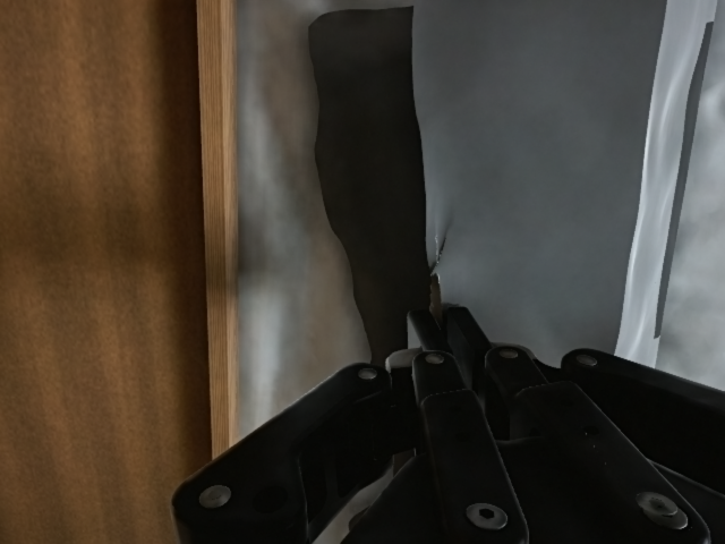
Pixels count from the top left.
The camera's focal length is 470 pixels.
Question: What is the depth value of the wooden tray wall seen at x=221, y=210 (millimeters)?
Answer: 180mm

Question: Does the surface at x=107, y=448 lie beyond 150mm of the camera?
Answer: yes

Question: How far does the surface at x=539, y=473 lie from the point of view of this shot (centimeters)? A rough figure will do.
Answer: 8cm

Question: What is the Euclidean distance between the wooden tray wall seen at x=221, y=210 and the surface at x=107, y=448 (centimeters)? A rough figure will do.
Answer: 15cm

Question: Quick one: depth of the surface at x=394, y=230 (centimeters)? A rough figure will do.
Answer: 21cm

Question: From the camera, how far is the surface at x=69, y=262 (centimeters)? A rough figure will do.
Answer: 20cm

